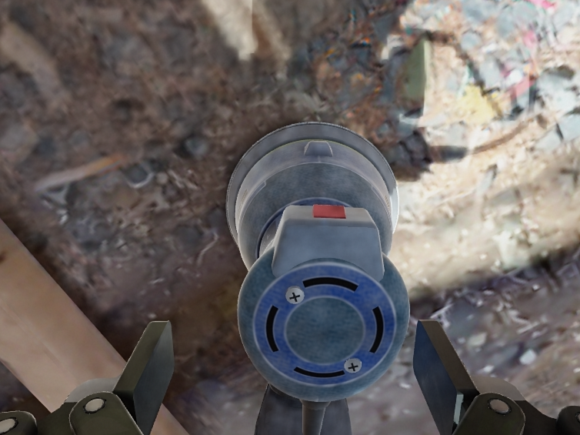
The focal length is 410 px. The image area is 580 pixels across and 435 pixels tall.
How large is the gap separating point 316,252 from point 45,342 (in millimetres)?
217

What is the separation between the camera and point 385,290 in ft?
0.503

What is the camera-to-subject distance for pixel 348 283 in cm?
15.1

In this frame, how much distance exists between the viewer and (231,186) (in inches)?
11.40

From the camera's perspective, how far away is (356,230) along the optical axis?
148mm

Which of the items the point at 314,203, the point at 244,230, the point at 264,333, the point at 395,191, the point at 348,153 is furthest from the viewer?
the point at 395,191

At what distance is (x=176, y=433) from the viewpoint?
330 mm

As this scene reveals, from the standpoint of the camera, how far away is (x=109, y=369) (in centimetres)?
30.3

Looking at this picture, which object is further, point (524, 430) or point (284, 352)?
point (284, 352)

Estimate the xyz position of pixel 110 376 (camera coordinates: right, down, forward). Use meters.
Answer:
(-0.131, 0.116, 0.300)

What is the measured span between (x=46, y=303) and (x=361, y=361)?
23.2 cm

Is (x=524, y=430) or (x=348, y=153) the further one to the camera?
(x=348, y=153)

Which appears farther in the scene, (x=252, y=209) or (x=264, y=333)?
(x=252, y=209)

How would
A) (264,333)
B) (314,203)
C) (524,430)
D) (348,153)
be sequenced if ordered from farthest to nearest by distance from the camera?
(348,153)
(314,203)
(264,333)
(524,430)

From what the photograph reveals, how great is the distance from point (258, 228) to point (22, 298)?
0.568ft

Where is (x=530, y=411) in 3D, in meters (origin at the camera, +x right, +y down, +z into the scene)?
(0.062, 0.050, 0.105)

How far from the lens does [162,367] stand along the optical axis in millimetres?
135

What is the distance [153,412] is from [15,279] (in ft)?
0.668

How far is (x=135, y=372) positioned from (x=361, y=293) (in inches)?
3.17

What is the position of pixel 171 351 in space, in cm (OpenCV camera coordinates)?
(-4.2, 4.8, 14.7)

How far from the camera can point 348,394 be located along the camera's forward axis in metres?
0.173

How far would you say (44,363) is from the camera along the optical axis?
0.879 feet

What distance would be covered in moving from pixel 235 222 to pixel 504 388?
0.674 feet
